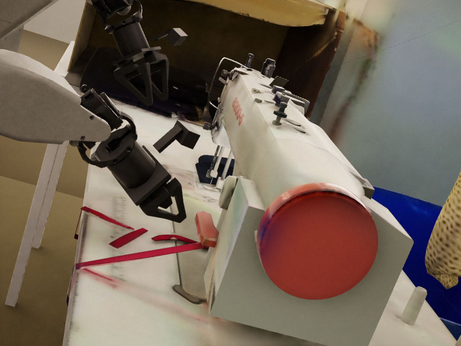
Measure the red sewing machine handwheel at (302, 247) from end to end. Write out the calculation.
Physical size ≈ 13.4 cm
Endpoints: (263, 268), (370, 214)
Apparent size = sqrt((370 - 263)^2 + (268 - 214)^2) = 120 px
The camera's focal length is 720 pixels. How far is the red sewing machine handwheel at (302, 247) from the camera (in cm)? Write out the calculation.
Distance from the camera = focal length * physical size / apparent size = 720 * 13.4 / 120 = 80.4 cm
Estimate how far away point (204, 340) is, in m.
0.893
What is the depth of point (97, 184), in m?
1.267
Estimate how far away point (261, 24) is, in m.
2.422
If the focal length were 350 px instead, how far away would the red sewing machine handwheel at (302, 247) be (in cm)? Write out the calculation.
Distance from the camera = focal length * physical size / apparent size = 350 * 13.4 / 120 = 39.1 cm
